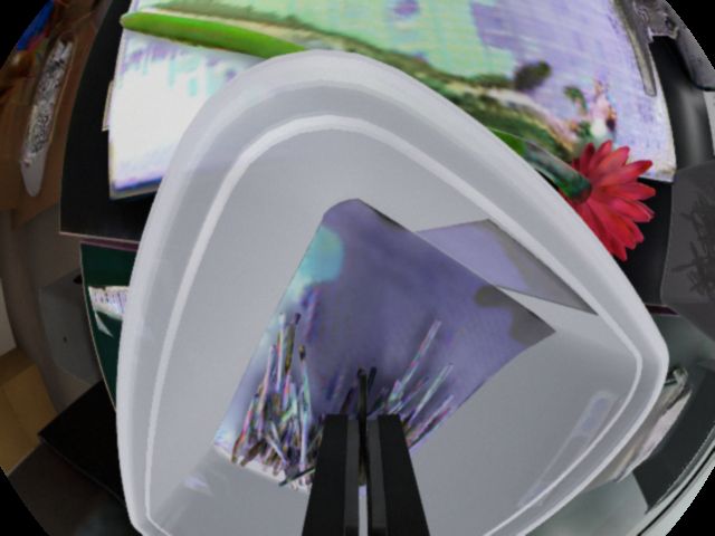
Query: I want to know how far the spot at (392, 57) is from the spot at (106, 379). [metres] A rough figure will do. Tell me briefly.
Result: distance from the spot at (392, 57) to the spot at (106, 379) is roughly 0.21 m
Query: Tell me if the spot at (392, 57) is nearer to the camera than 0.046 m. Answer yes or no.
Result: no
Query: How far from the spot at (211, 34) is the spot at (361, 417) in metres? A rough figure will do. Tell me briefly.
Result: The spot at (211, 34) lies at a distance from the spot at (361, 417) of about 0.14 m.
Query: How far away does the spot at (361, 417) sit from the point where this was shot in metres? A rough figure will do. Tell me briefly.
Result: From the lens, the spot at (361, 417) is about 0.08 m away.
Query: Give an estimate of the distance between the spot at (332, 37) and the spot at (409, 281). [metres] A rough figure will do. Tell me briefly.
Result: The spot at (332, 37) and the spot at (409, 281) sit about 0.09 m from each other.
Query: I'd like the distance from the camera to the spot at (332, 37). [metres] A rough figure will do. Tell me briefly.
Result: The spot at (332, 37) sits 0.07 m from the camera.
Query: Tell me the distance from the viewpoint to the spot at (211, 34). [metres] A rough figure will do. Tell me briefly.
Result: The distance between the lens and the spot at (211, 34) is 0.07 m.
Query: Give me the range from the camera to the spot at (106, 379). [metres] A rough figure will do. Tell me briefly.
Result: The spot at (106, 379) lies at roughly 0.11 m from the camera.
